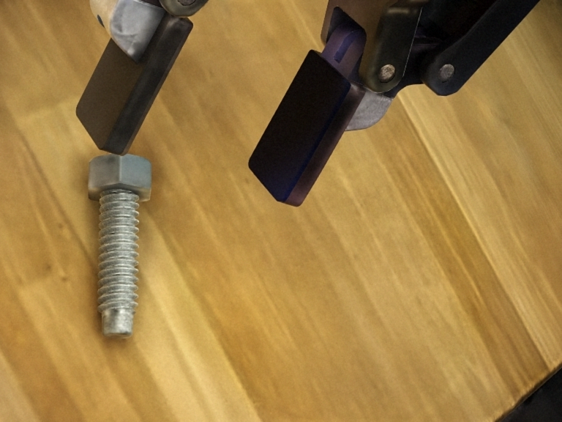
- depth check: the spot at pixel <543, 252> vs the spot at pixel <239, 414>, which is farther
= spot at pixel <543, 252>
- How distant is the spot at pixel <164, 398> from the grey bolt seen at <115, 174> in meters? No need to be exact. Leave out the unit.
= 0.06
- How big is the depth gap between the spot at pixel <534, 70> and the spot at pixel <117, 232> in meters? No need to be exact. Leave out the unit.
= 0.18
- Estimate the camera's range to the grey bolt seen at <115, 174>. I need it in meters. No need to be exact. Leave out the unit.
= 0.34
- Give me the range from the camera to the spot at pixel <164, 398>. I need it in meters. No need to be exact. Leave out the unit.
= 0.34
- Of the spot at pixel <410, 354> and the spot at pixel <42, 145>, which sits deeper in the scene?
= spot at pixel <410, 354>
